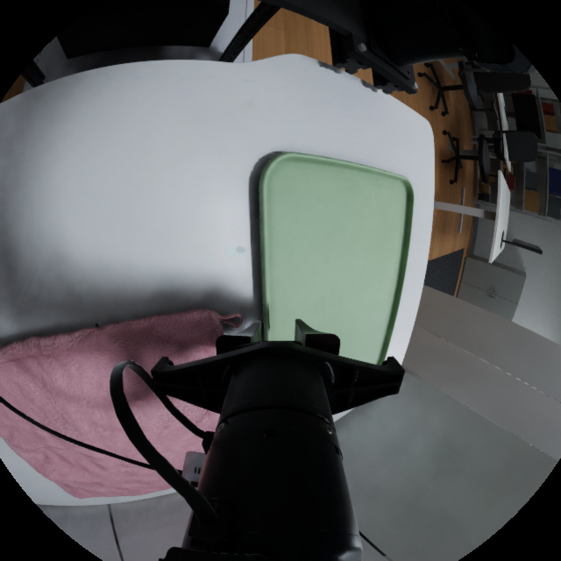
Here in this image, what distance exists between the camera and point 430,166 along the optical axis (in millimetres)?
333

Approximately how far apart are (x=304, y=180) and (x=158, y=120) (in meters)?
0.145

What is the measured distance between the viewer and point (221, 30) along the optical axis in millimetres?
353

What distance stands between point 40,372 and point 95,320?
0.280 feet

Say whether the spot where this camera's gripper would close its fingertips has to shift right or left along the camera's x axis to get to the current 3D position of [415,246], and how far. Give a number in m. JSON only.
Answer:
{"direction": "right", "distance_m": 0.252}

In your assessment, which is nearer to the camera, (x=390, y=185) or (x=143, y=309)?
(x=143, y=309)

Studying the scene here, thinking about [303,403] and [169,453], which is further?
[169,453]

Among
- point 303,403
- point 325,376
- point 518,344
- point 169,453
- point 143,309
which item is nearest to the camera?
point 303,403

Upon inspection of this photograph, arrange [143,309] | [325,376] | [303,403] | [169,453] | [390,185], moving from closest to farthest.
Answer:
1. [303,403]
2. [325,376]
3. [143,309]
4. [169,453]
5. [390,185]

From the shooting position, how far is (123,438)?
174 mm

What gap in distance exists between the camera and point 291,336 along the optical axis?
263 mm

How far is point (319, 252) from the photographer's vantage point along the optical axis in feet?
0.806

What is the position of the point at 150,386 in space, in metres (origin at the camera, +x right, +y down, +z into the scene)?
(-0.055, 0.045, 0.079)

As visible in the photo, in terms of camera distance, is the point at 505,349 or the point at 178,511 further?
the point at 505,349

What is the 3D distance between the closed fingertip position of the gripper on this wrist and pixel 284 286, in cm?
4.7

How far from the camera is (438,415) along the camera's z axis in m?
0.389

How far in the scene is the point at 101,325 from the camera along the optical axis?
0.151 meters

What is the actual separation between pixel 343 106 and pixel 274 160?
0.130 meters

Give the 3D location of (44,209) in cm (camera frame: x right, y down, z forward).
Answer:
(-17.9, -5.3, 10.0)

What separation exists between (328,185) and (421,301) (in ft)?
3.669

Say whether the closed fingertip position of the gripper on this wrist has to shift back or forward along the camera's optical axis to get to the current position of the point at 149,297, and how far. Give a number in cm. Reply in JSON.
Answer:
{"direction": "back", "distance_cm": 4.5}

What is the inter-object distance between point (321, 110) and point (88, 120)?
0.716 feet

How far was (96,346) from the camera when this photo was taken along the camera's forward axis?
0.137 meters

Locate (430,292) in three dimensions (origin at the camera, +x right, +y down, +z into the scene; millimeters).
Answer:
(866, 68, 1121)

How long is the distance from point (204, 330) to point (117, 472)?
0.274 metres

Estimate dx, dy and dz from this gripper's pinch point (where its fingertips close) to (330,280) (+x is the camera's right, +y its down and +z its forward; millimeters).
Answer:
(61, -49, 53)

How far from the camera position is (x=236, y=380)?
107mm
